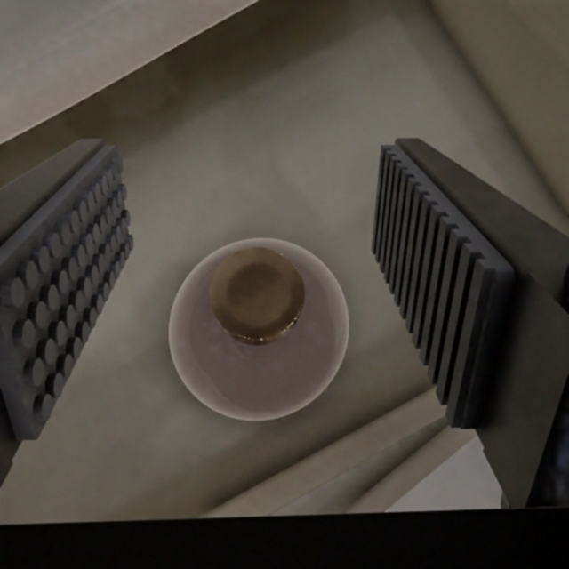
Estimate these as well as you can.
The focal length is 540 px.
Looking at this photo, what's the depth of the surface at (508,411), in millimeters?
56
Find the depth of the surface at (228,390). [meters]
0.203
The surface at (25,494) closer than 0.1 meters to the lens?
Nope
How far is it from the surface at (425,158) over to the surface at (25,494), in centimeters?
23.9
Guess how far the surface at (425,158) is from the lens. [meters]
0.088
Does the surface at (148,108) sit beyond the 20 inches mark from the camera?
Nope
